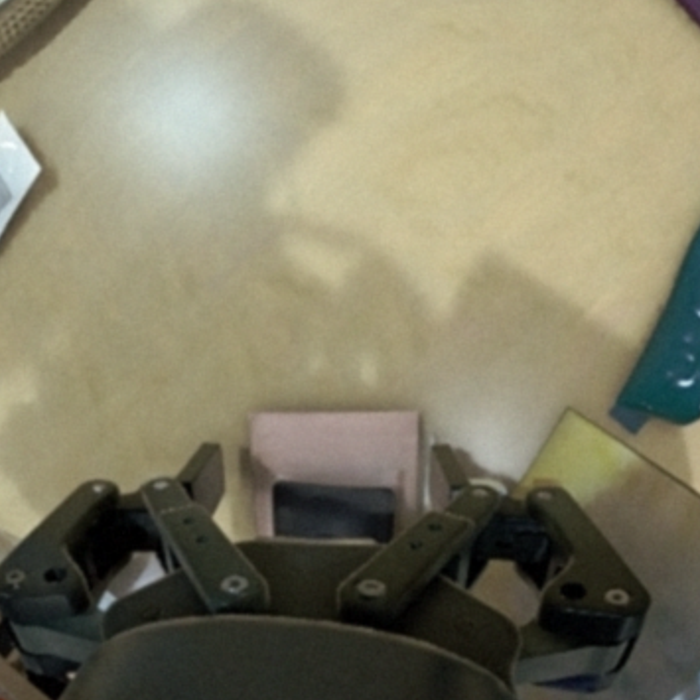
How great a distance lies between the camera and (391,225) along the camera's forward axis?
171 mm

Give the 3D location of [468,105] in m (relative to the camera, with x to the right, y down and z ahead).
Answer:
(0.049, -0.100, 0.162)

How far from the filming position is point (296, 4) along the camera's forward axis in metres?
0.154

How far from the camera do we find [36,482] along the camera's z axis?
194 mm

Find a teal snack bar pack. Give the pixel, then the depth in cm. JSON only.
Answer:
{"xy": [691, 367], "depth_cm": 15.8}

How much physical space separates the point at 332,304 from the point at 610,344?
12.5 cm

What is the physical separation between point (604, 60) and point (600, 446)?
0.567 ft

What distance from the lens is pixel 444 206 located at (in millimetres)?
170

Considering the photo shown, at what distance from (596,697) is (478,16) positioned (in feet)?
0.827

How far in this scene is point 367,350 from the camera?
18.0 centimetres

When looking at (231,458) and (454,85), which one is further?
(231,458)

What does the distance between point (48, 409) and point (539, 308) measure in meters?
0.232

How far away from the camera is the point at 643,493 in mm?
117

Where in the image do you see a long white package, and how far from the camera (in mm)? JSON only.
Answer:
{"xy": [2, 162], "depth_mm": 149}

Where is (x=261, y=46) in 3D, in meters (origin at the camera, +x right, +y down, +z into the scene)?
(-0.038, -0.128, 0.157)

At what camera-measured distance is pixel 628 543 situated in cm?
11.2

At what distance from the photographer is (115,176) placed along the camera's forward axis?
16.7 cm

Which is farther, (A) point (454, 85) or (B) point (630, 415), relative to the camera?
(B) point (630, 415)
